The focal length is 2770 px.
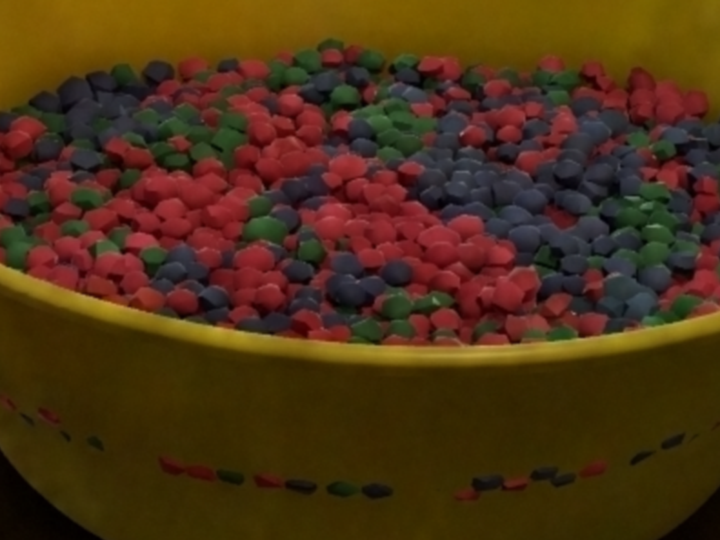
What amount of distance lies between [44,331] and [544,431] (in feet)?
0.216

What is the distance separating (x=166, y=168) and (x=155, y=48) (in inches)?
1.63

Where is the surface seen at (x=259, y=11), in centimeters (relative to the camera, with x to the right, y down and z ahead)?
(-1.8, -4.5, 48.8)

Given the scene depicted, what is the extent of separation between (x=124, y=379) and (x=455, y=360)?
4.5cm

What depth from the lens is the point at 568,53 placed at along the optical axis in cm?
48.4

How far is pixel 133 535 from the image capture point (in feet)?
1.296

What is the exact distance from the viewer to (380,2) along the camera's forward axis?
491 millimetres

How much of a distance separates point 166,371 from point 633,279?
8.6 cm

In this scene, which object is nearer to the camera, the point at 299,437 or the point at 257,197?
the point at 299,437

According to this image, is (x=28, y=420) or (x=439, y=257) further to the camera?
(x=439, y=257)

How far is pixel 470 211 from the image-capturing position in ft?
1.410

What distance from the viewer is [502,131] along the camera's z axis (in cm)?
45.6

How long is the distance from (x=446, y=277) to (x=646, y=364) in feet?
0.208

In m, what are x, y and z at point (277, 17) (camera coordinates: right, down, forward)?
(-0.015, -0.045, 0.489)

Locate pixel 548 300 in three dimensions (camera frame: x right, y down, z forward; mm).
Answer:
(27, 4, 399)

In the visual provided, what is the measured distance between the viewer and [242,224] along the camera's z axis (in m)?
0.429

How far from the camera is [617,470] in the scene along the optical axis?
37.4cm

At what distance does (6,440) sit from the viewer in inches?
15.89

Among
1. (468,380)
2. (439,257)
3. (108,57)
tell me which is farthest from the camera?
(108,57)

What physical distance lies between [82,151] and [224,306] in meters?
0.054

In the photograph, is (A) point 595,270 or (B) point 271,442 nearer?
(B) point 271,442

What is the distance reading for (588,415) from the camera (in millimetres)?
357

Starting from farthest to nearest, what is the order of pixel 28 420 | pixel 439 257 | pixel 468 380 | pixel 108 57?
pixel 108 57 → pixel 439 257 → pixel 28 420 → pixel 468 380
